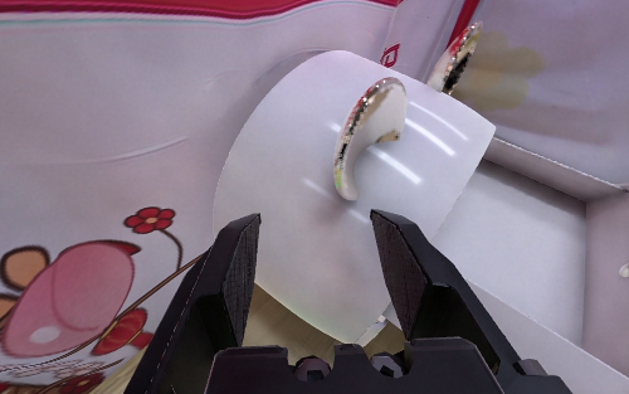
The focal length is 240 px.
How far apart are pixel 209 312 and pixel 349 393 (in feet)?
0.152

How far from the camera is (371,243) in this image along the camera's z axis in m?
0.139

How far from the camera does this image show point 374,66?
19.7 centimetres

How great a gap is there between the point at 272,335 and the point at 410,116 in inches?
11.07

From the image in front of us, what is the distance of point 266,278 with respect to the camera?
0.189m

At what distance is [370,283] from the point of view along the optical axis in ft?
0.470

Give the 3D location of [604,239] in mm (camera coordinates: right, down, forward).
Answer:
(212, 31, 177)

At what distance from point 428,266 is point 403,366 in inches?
1.51

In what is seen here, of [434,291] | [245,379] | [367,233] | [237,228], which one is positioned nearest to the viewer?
[245,379]

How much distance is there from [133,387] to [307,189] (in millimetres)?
116

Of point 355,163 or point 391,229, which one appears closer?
point 391,229

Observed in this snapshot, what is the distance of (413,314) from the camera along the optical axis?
70 millimetres

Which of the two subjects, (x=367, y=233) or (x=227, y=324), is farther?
(x=367, y=233)

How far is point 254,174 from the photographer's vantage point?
0.542 ft

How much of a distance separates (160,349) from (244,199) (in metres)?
0.122

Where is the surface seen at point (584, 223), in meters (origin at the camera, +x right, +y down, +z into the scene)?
(0.230, 0.022, 0.206)

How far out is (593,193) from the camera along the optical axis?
0.207 metres

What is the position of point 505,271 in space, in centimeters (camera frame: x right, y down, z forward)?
(13.7, 5.3, 17.4)

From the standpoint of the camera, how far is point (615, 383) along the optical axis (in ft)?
0.345

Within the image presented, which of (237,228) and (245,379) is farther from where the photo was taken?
(237,228)

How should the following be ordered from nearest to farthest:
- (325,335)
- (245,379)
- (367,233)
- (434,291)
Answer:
(245,379) → (434,291) → (367,233) → (325,335)

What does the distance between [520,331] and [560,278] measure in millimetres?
92

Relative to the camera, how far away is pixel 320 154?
15.2 centimetres
